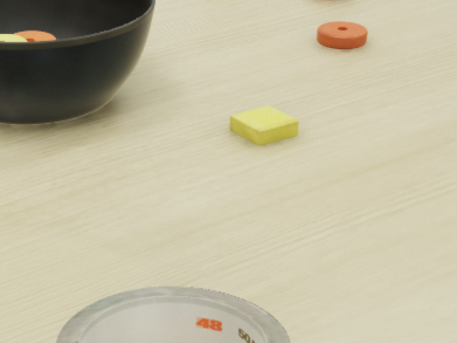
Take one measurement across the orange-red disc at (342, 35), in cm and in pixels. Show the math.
Real span: about 3.6 cm
Endpoints: (317, 35), (366, 35)
Apparent span = 366 - 317 = 49 px
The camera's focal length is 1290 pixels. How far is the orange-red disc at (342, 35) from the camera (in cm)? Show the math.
Distance = focal length * real span / apparent span = 1290 * 3.6 / 49 = 94.8 cm
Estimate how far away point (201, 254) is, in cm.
68.6
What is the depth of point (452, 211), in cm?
72.4
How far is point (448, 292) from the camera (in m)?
0.646
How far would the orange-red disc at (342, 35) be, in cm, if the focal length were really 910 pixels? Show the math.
Distance = focal length * real span / apparent span = 910 * 3.6 / 49 = 66.9 cm
